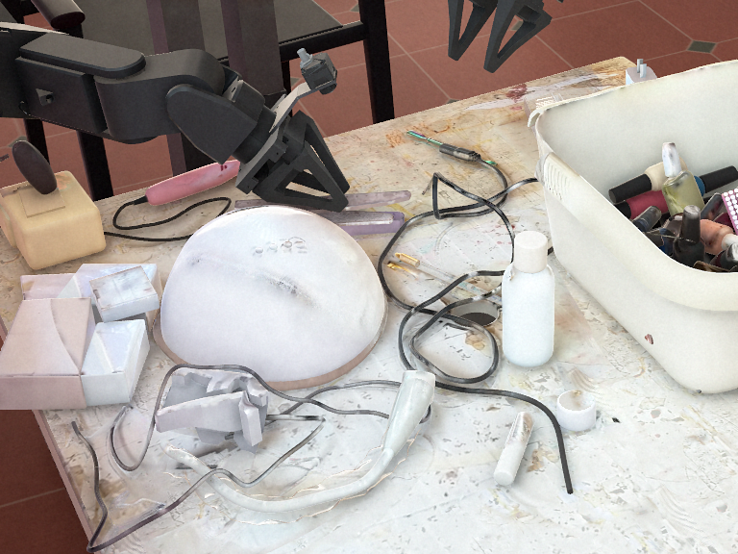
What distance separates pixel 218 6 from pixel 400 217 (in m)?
1.230

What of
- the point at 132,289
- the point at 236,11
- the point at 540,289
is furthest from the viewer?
the point at 236,11

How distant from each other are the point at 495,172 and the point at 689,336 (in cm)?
41.3

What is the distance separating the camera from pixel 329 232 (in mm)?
1397

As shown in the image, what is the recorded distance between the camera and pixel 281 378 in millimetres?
1340

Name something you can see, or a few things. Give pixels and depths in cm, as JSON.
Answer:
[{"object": "greyish mauve nail file", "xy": [388, 199], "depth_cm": 152.9}, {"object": "yellow-green bottle", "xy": [678, 191], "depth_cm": 145.9}, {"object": "white uv nail lamp", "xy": [314, 317], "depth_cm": 133.5}, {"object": "yellow-beige box", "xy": [38, 233], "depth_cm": 151.5}]

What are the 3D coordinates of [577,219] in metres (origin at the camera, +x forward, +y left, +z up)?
(1.384, -0.180, 0.050)

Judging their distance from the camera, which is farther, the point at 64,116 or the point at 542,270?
the point at 64,116

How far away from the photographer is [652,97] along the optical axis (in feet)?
4.877

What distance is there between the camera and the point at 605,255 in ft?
4.436

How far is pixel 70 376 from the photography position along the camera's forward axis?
1.327m

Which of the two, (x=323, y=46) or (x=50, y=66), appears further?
(x=323, y=46)

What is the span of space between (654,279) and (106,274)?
0.515 m

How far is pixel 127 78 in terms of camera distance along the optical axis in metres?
1.455

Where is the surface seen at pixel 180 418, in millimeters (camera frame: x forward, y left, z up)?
(1242, 147, -110)

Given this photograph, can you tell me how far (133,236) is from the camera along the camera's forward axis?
157.0 cm

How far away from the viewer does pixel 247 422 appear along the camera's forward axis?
1.245 meters

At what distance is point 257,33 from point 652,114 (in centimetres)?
63.9
